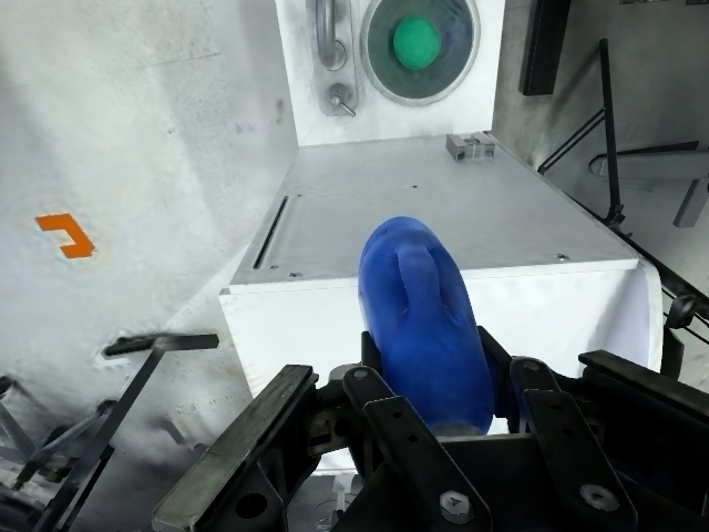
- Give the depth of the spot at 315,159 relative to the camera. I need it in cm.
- approximately 53.6 cm
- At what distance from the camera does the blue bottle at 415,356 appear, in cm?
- approximately 12.6 cm
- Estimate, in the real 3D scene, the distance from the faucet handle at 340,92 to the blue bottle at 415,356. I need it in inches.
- approximately 18.5 in
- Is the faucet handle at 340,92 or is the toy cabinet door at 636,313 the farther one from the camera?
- the faucet handle
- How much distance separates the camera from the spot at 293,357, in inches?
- approximately 12.4 in
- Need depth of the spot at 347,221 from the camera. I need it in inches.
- approximately 13.7 in
